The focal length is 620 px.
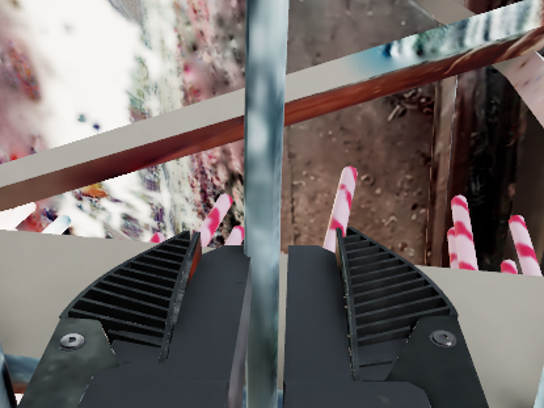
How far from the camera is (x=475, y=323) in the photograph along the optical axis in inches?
9.24

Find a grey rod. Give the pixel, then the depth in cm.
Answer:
[260, 46], 14.4 cm

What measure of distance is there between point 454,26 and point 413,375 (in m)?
0.304

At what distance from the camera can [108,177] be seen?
1.066ft

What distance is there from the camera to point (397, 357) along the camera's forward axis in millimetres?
125

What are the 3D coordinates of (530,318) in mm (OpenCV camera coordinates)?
(100, 44, 236)

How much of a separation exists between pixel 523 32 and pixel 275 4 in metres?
0.298

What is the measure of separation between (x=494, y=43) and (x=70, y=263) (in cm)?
28.2

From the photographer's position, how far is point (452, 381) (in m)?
0.117

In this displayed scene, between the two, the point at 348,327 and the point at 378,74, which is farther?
the point at 378,74

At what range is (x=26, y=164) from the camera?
29.4cm

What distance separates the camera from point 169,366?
124 mm

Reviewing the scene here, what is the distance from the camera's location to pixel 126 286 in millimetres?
147

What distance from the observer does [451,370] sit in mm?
119

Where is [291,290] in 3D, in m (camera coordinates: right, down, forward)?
(0.005, 0.021, 0.153)

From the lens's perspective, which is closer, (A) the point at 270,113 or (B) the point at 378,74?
(A) the point at 270,113

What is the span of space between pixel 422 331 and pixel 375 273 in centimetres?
2.3

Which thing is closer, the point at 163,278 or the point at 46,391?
the point at 46,391
